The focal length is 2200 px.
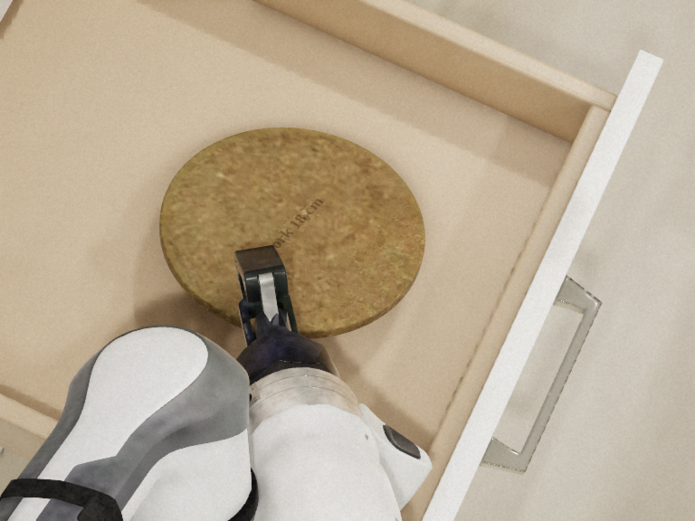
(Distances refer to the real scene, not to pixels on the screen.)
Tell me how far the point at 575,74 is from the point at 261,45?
893mm

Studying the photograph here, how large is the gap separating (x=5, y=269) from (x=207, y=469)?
0.443 metres

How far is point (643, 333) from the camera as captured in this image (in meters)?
2.412

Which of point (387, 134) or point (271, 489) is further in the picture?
point (387, 134)

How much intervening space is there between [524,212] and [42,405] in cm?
38.3

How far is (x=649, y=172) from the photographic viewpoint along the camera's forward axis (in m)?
2.472

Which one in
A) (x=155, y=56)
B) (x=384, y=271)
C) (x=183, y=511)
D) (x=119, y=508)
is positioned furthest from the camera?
(x=155, y=56)

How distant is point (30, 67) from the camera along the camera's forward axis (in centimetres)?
166.1

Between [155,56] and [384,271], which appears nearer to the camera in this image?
[384,271]

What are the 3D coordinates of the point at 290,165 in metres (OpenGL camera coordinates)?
(-0.042, 0.070, -1.620)

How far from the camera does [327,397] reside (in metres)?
1.336

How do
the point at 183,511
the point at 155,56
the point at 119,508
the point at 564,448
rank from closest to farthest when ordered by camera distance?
the point at 119,508 < the point at 183,511 < the point at 155,56 < the point at 564,448

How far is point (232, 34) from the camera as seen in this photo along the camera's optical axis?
1.677m

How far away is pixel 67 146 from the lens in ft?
5.390

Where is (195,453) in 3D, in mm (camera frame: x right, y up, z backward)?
(-84, -106, -1206)

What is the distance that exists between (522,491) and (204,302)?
0.893 m

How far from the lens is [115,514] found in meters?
1.144

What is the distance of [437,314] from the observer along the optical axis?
161.5 centimetres

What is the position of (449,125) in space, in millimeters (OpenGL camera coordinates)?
(77, 102, -1661)

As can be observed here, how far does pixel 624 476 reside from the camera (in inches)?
92.97

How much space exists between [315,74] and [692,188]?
0.900 metres

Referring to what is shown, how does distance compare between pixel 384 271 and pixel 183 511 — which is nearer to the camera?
pixel 183 511

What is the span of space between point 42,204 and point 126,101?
10.2 centimetres
